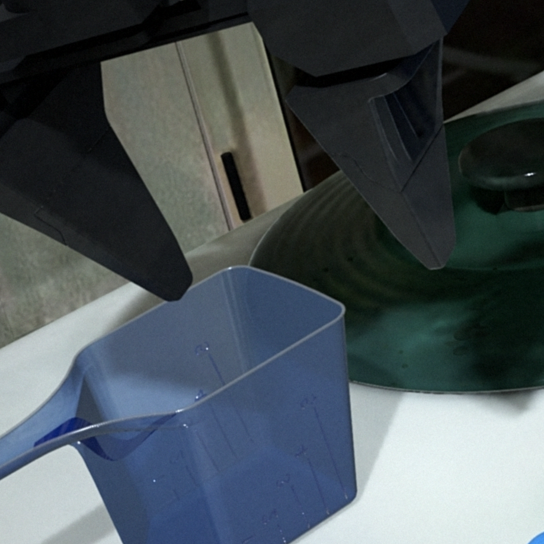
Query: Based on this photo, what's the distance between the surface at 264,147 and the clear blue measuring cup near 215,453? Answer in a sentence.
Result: Going straight from the surface at 264,147 to the clear blue measuring cup near 215,453 covers 5.1 feet.
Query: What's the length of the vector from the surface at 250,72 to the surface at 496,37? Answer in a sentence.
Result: From the surface at 250,72 to the surface at 496,37 it is 1.5 feet.
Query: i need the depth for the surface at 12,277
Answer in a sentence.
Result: From where the picture was taken, the surface at 12,277 is about 6.2 feet away.
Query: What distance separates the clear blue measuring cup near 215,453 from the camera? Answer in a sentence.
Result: From where the picture was taken, the clear blue measuring cup near 215,453 is about 1.5 feet away.
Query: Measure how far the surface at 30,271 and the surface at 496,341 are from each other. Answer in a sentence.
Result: Going straight from the surface at 30,271 to the surface at 496,341 covers 4.6 feet.
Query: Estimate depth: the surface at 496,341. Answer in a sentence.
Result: The camera is separated from the surface at 496,341 by 1.8 feet.
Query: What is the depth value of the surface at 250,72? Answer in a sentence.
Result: Relative to the camera, the surface at 250,72 sits at a depth of 6.4 feet.
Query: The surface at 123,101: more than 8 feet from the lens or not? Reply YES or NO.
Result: NO
